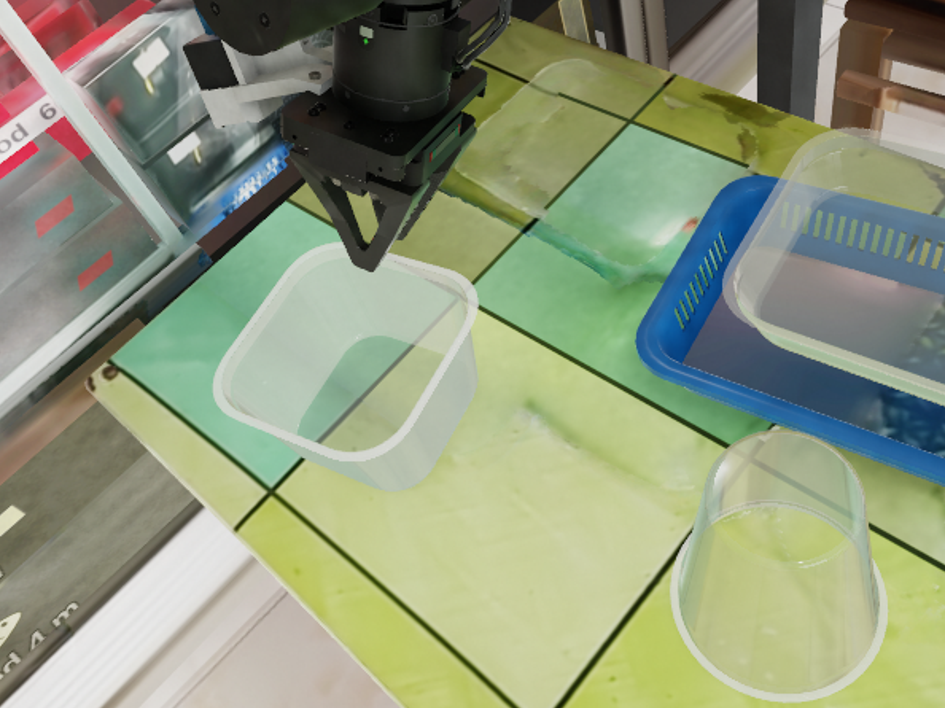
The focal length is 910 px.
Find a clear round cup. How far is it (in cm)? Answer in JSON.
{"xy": [772, 594], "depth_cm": 38.0}
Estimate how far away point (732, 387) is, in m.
0.499
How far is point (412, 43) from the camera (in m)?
0.402
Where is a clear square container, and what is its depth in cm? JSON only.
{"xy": [323, 346], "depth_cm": 62.2}
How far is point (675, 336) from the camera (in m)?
0.554
